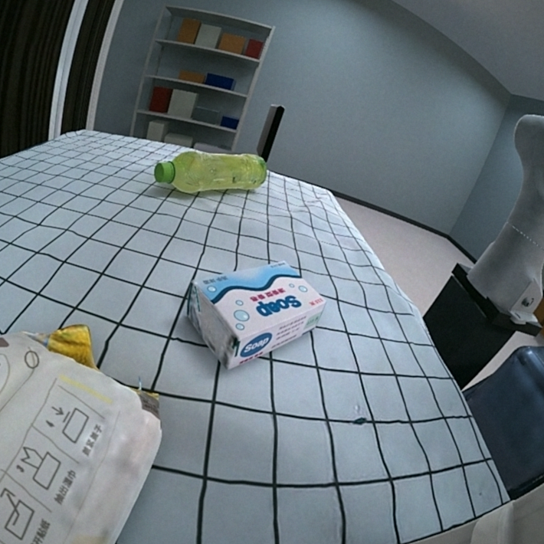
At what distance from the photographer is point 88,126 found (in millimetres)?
1038

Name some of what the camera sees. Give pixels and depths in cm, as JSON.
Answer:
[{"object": "soap box", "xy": [244, 326], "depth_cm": 18.1}, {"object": "green clear bottle", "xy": [244, 169], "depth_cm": 46.2}]

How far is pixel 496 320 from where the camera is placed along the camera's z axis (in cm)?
40.6

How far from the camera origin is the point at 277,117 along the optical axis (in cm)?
154.7

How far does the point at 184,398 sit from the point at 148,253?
160 mm

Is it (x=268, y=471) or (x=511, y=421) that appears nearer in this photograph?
(x=268, y=471)

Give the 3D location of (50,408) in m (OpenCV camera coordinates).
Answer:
(-0.082, 0.051, 0.077)

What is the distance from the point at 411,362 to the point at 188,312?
0.212 meters

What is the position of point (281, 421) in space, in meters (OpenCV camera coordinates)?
(0.006, 0.093, 0.162)

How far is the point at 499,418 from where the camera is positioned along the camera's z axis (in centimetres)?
31.6

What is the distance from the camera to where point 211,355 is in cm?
19.3

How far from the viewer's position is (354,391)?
8.09 inches

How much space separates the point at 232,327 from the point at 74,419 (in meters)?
0.110

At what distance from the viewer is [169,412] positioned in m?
0.147

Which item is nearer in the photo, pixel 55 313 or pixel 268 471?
pixel 268 471

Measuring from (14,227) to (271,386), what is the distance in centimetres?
30.2

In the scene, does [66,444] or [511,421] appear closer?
[66,444]

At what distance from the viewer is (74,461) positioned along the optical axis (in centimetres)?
6.7
